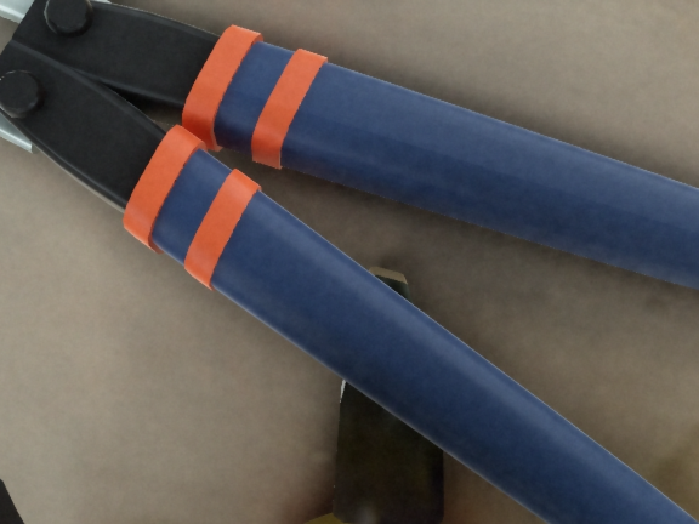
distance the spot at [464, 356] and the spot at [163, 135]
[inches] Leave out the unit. 2.5
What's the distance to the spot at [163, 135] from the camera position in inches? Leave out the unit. 4.5
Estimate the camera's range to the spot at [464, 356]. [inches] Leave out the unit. 4.4
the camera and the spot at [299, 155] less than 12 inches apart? Yes.
